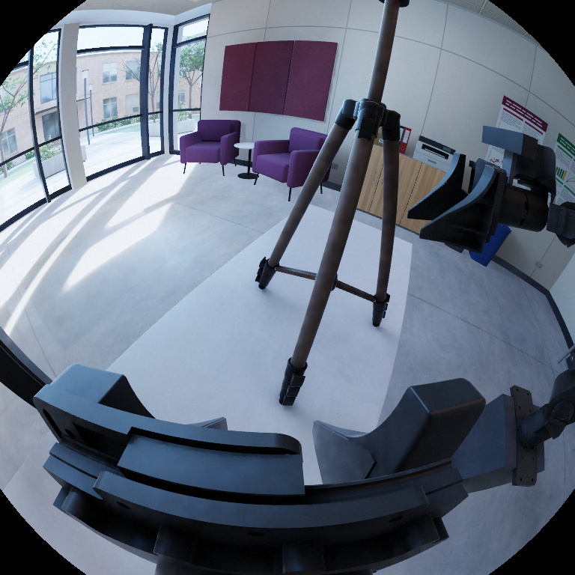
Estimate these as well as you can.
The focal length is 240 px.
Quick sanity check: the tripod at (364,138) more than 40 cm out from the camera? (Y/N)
N

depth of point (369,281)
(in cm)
57.0

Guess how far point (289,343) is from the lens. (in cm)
41.2

